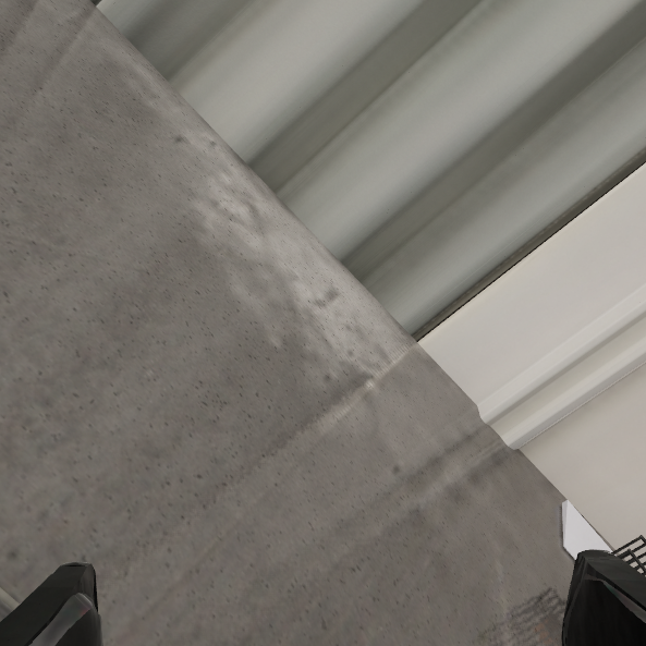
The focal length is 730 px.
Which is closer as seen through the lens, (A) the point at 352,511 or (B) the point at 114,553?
(B) the point at 114,553

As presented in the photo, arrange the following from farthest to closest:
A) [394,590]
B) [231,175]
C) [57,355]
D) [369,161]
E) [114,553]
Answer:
1. [369,161]
2. [231,175]
3. [394,590]
4. [57,355]
5. [114,553]

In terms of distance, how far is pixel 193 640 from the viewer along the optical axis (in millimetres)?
328

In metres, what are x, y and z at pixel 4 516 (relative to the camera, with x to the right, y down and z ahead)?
(-0.128, 0.078, 0.294)

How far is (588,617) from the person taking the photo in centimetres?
9.1

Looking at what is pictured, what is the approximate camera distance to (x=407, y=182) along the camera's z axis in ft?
2.655

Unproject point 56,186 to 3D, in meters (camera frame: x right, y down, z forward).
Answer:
(-0.177, -0.091, 0.479)

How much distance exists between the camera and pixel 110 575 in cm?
31.6

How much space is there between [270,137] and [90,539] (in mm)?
576

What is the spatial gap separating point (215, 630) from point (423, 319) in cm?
55.9

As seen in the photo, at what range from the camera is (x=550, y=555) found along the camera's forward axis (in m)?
0.746

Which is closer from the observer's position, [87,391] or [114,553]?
[114,553]

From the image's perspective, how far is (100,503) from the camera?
1.104 ft

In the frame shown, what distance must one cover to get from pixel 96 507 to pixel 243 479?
0.114 metres

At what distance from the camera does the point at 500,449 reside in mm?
845

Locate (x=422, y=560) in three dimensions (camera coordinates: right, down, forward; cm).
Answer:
(7.1, 17.1, 53.5)

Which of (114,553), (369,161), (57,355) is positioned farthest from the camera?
(369,161)

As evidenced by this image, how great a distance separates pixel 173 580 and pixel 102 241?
0.771 ft

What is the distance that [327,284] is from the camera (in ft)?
2.485

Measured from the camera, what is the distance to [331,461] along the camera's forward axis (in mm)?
527

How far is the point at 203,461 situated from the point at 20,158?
0.232 m

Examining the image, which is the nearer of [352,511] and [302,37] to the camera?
[352,511]

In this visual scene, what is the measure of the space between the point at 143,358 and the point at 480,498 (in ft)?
1.306
